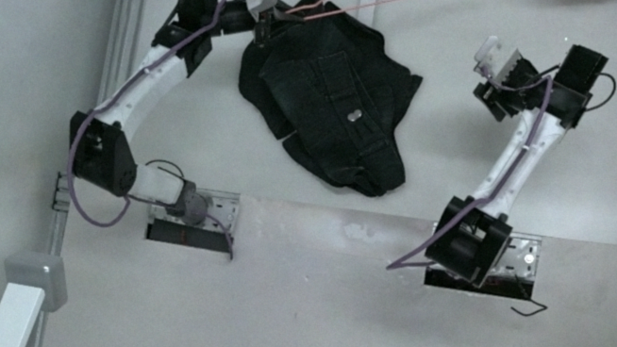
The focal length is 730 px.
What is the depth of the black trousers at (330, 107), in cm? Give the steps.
Physical size ≈ 28.4 cm
Endpoints: (285, 150), (387, 55)
Size in the image = √((387 − 285)² + (150 − 55)²) = 139 px
Distance from the camera = focal length × physical size ÷ size in the image = 730 × 28.4 ÷ 139 = 149.2 cm
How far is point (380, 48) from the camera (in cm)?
147.8
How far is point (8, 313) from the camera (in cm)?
54.5
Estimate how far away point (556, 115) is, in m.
1.010
